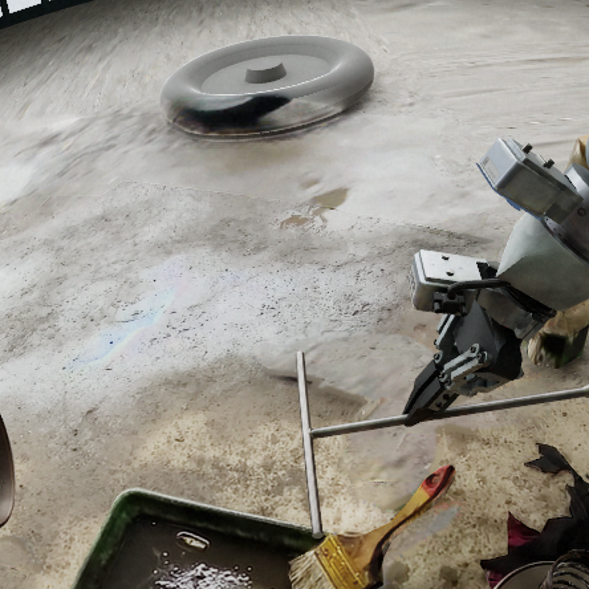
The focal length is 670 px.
The estimated depth of the wheel seen at x=275, y=98 from the camera is 135 cm.
In terms of distance to the camera, between the green oil tray seen at x=203, y=579 and the surface at x=250, y=68 the larger belongs to the surface at x=250, y=68.
Of the surface at x=438, y=297 and the surface at x=166, y=520, the lower depth value goes to the surface at x=438, y=297.
The estimated depth of the surface at x=312, y=122 from the camera is 140 cm.
The distance between the camera and the surface at x=388, y=537 comes out to 56 cm.
From the viewpoint of this photo, the surface at x=348, y=61 is 146 cm away.
The surface at x=303, y=63 lies at roughly 159 cm from the camera.
